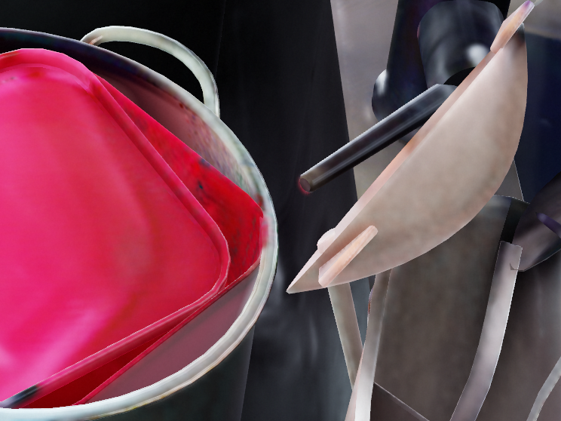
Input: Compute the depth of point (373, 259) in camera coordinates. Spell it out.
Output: Fifty centimetres
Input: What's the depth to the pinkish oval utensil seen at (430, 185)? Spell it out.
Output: Forty-nine centimetres
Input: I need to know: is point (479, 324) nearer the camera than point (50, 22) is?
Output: Yes
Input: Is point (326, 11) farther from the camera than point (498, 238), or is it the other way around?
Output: Point (326, 11)
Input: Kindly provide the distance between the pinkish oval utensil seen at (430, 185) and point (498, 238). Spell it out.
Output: Nine centimetres
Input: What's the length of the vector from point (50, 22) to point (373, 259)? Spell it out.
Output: Thirty-nine centimetres
